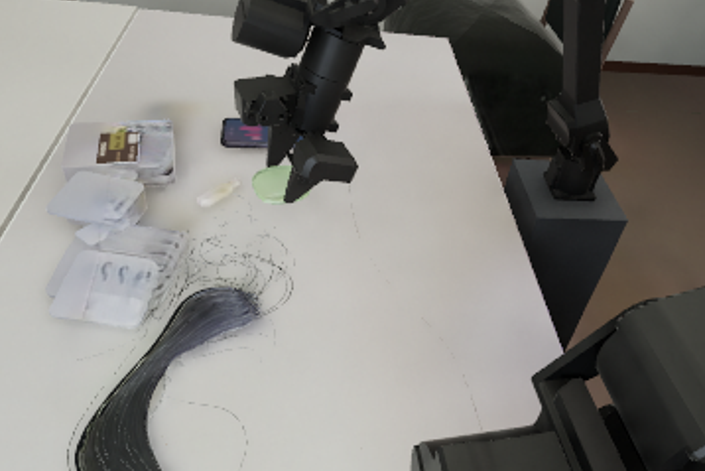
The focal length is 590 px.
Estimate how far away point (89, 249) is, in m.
0.622
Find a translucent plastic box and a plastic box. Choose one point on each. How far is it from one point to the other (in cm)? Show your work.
Translucent plastic box: at (164, 245), depth: about 64.3 cm
Plastic box: at (89, 194), depth: about 66.7 cm
Offset across the image: about 11.0 cm
Depth offset = 66.7 - 64.3 = 2.4 cm
Total distance = sqrt(offset across the image^2 + depth offset^2) = sqrt(11.0^2 + 2.4^2) = 11.3 cm
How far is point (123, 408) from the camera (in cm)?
50.4
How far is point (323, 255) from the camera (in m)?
0.697
